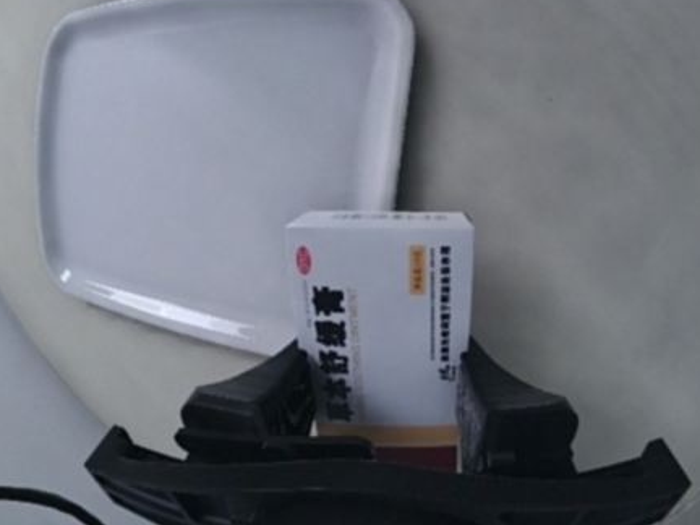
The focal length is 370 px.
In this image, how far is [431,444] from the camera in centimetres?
13.7

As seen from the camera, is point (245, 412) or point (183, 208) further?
point (183, 208)

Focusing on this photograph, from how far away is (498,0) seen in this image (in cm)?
13.4

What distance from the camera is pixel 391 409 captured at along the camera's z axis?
0.436 feet

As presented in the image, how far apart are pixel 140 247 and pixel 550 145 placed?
24.0cm

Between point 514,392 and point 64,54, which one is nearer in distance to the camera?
point 514,392

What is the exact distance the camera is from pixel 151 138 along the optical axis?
18.3cm

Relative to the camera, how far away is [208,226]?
7.56 inches

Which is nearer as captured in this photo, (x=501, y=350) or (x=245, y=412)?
(x=245, y=412)

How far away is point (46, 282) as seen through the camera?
24.6 cm

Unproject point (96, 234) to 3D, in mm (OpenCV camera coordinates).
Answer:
(-174, -13, 211)

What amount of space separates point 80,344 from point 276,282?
0.709 ft

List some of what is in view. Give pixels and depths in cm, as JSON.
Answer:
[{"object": "white tray", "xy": [266, 96], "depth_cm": 16.5}]

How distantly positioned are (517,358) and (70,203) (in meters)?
0.311

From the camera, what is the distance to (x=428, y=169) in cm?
16.8

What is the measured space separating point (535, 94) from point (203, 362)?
25.3 centimetres

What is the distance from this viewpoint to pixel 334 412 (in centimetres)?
13.7

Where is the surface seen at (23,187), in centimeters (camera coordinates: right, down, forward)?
(-28.0, -4.9, 22.2)
